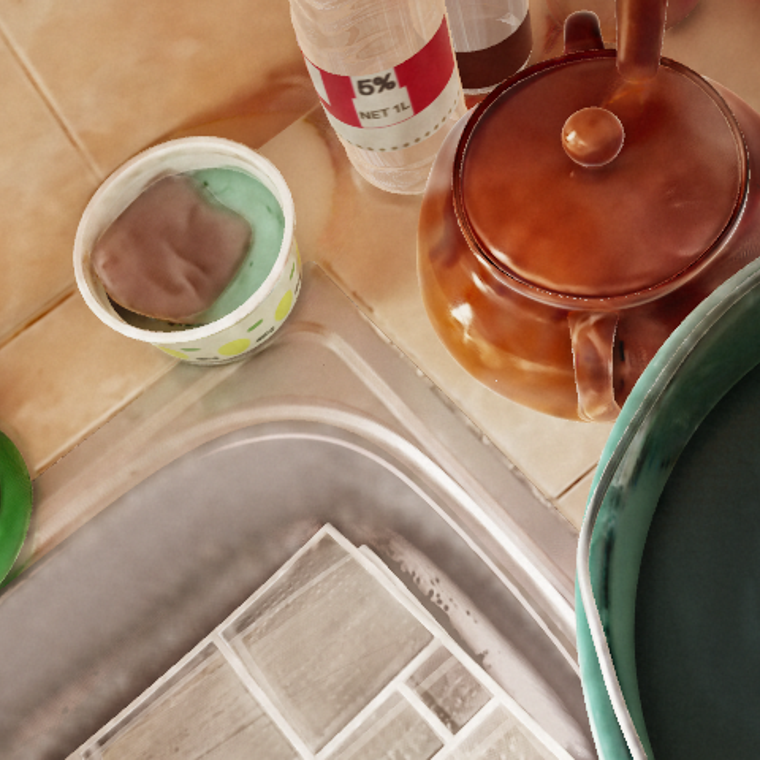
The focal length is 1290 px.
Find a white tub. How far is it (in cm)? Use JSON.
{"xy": [269, 197], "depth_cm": 75.7}
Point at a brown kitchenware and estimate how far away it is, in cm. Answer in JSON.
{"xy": [635, 56], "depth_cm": 64.9}
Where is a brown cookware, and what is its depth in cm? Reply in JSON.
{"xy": [580, 219], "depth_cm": 61.6}
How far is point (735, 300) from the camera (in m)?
0.421
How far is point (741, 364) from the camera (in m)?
0.458
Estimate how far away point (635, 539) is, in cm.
43.1
